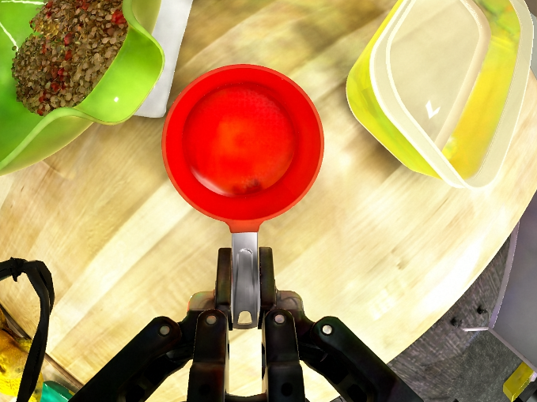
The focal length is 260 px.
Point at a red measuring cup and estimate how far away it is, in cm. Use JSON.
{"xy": [241, 162], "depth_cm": 14.4}
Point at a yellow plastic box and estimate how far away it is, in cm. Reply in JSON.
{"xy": [438, 51], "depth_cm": 14.3}
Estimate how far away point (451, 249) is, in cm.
19.4
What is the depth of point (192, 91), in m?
0.104
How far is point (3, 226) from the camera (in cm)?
17.4
